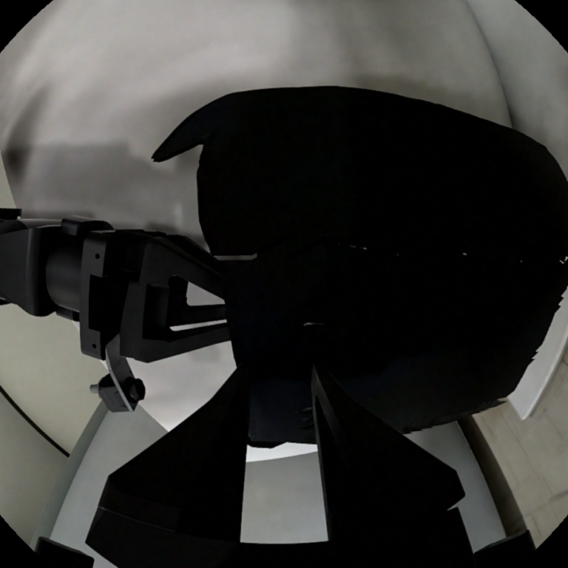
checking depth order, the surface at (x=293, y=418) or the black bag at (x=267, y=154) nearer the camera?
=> the black bag at (x=267, y=154)
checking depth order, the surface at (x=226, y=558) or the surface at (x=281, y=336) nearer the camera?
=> the surface at (x=226, y=558)
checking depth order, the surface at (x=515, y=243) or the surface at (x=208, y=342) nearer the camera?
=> the surface at (x=515, y=243)
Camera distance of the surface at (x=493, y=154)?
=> 0.089 meters
